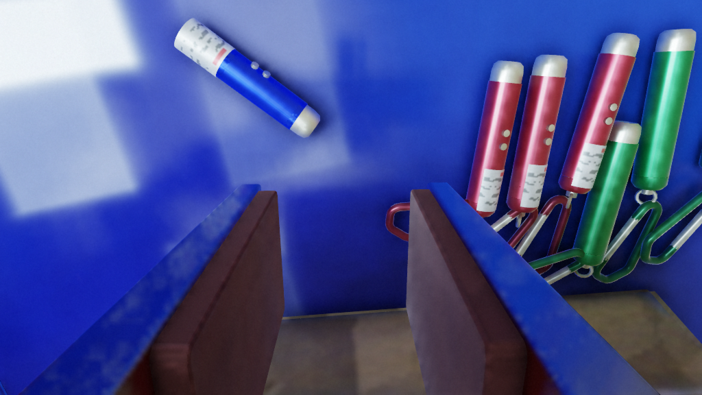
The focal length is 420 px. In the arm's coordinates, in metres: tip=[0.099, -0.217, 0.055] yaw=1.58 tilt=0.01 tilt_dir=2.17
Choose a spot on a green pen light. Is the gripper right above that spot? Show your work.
Green pen light: pixel (668, 95)
Spot straight below the gripper: (345, 138)
Error right in the image ≈ 0.128 m
Error up in the image ≈ 0.019 m
Image right, in the arm's axes = (cos(yaw), sin(yaw)) = (cos(1.58), sin(1.58)) = (-0.009, 1.000)
Image up, in the arm's axes = (-sin(yaw), cos(yaw)) = (-1.000, -0.009)
Move = error right × image right + error up × image up = 0.128 × (-0.009, 1.000) + 0.019 × (-1.000, -0.009) = (-0.020, 0.128) m
Goal = tip + move = (0.099, -0.217) + (-0.020, 0.128) = (0.079, -0.089) m
Distance to move = √((-0.020)² + 0.128²) = 0.130 m
Lined up (within 0.02 m)? 0.130 ≥ 0.02, so no
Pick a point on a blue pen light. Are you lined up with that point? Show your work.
Blue pen light: pixel (245, 77)
Spot straight below the gripper: (345, 138)
Error right in the image ≈ -0.039 m
Error up in the image ≈ 0.026 m
Image right, in the arm's axes = (cos(yaw), sin(yaw)) = (cos(1.58), sin(1.58)) = (-0.009, 1.000)
Image up, in the arm's axes = (-sin(yaw), cos(yaw)) = (-1.000, -0.009)
Move = error right × image right + error up × image up = -0.039 × (-0.009, 1.000) + 0.026 × (-1.000, -0.009) = (-0.026, -0.039) m
Goal = tip + move = (0.099, -0.217) + (-0.026, -0.039) = (0.073, -0.256) m
Distance to move = √((-0.026)² + (-0.039)²) = 0.047 m
Lined up (within 0.02 m)? 0.047 ≥ 0.02, so no
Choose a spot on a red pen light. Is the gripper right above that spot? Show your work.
Red pen light: pixel (535, 158)
Spot straight below the gripper: (345, 138)
Error right in the image ≈ 0.078 m
Error up in the image ≈ -0.007 m
Image right, in the arm's axes = (cos(yaw), sin(yaw)) = (cos(1.58), sin(1.58)) = (-0.009, 1.000)
Image up, in the arm's axes = (-sin(yaw), cos(yaw)) = (-1.000, -0.009)
Move = error right × image right + error up × image up = 0.078 × (-0.009, 1.000) + (-0.007) × (-1.000, -0.009) = (0.006, 0.078) m
Goal = tip + move = (0.099, -0.217) + (0.006, 0.078) = (0.105, -0.139) m
Distance to move = √(0.006² + 0.078²) = 0.078 m
Lined up (within 0.02 m)? 0.078 ≥ 0.02, so no
